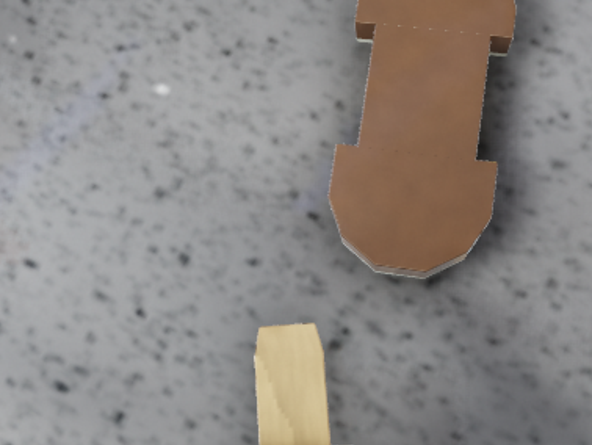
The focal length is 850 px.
**Question:** If I drew a straight line from the spot at 25,68 to the spot at 458,65, how long would it be?
a) 8 cm
b) 14 cm
c) 24 cm
d) 43 cm
**Answer:** a

**Question:** So how far away from us is the spot at 312,187 in this picture?
a) 53 cm
b) 15 cm
c) 28 cm
**Answer:** b

**Question:** How far is the spot at 312,187 from the spot at 196,187, in centimeters? Round it.
**Answer:** 2 cm

**Question:** I want to know how far the spot at 25,68 is from the camera.
a) 16 cm
b) 7 cm
**Answer:** a

**Question:** depth from camera for the spot at 458,65
a) 51 cm
b) 7 cm
c) 27 cm
d) 14 cm
**Answer:** d

**Question:** How far does the spot at 196,187 lie from the point of view of this shot?
a) 32 cm
b) 15 cm
**Answer:** b

**Question:** distance camera the spot at 453,66
a) 25 cm
b) 14 cm
**Answer:** b

